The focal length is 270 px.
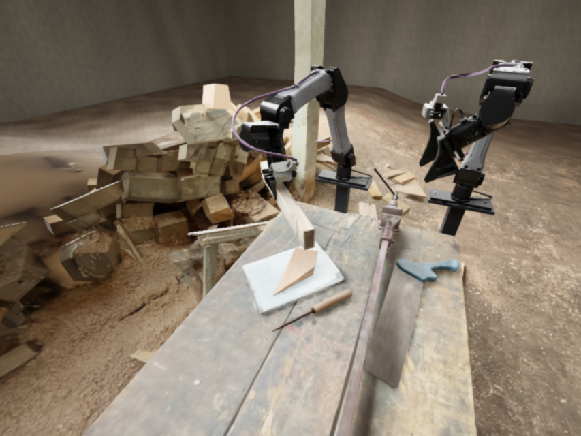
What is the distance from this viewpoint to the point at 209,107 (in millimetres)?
1075

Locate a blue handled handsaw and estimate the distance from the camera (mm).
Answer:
(395, 306), 634 mm

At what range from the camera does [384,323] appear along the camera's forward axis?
601mm

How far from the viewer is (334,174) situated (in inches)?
46.20

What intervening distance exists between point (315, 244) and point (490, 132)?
520 millimetres

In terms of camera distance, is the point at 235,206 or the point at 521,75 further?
the point at 235,206

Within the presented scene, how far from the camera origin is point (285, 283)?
68.6 cm

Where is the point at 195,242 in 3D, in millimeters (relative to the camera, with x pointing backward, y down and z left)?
(-1318, 118, 449)

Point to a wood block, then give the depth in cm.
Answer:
(212, 99), 105.8 cm

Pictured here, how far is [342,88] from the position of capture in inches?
33.21

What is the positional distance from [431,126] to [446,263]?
373mm

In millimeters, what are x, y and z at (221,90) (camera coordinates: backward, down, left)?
(-1080, -501, 271)

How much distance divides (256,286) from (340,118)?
626mm

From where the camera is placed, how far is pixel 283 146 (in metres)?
0.773

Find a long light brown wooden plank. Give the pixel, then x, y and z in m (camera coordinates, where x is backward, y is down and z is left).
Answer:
(304,226), at (-0.664, 0.021, -0.034)

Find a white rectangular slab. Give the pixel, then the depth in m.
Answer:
(264, 286), 0.694 m

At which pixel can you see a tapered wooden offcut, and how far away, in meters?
(300, 257), 0.737 meters

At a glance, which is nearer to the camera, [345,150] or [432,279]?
[432,279]

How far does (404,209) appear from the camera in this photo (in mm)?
2333

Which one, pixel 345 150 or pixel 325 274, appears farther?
pixel 345 150

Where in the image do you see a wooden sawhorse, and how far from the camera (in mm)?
(250, 231), 1240 mm

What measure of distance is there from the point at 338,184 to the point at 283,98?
0.500 m

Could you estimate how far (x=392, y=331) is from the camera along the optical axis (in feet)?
1.916
